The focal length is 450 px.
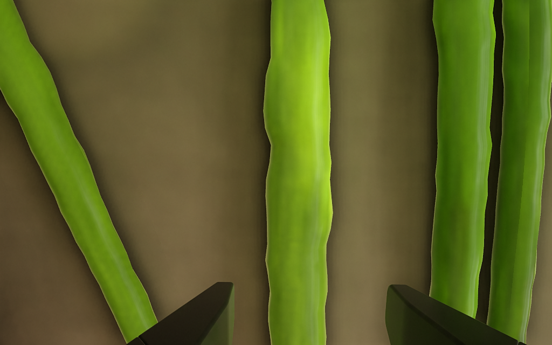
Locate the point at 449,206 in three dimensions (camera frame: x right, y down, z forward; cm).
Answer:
(5.6, 1.1, 14.3)

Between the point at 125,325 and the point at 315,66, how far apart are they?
10.4 centimetres

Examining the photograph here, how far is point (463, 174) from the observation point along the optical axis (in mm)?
140

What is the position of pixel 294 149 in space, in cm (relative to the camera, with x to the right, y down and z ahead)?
(0.6, -0.7, 13.7)

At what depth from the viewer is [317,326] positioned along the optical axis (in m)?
0.146

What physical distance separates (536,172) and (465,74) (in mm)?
40

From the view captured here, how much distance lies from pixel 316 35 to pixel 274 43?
1.4 centimetres

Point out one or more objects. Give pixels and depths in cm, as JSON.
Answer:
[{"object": "long green strip", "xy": [297, 69], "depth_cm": 13.3}]

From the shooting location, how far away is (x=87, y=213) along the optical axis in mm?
142

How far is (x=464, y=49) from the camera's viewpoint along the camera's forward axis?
0.135 meters

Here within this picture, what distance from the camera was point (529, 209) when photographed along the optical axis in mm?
144

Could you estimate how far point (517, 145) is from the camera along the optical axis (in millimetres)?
144

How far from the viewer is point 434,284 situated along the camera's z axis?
15.2 cm

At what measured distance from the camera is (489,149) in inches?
5.55
